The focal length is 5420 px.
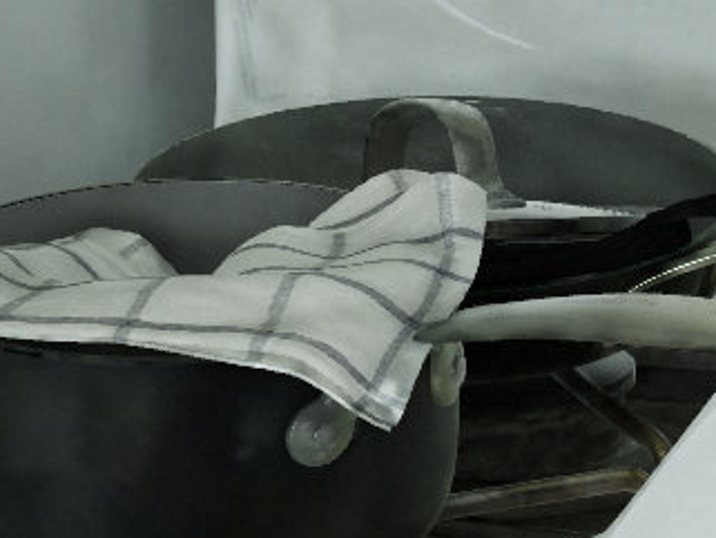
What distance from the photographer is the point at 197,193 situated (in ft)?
5.513

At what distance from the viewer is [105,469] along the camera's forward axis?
1537 millimetres

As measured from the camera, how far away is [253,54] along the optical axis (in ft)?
6.635

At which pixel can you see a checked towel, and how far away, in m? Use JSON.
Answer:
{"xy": [313, 286], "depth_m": 1.522}

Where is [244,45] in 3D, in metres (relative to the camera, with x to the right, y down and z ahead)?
(-0.042, -0.083, 2.022)

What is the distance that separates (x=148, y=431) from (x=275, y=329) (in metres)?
0.055

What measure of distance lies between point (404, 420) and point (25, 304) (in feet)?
0.390

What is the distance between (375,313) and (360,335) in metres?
0.013

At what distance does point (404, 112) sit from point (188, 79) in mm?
296

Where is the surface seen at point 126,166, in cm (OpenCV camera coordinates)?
(-8.8, -3.9, 204.9)

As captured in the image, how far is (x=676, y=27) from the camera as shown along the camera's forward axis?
1.968 metres

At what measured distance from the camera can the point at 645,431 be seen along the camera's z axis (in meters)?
1.706

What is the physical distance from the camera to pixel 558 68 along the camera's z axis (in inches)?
78.09

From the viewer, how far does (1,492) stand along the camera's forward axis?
155.6 cm

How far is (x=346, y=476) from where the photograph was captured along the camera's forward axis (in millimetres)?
1553
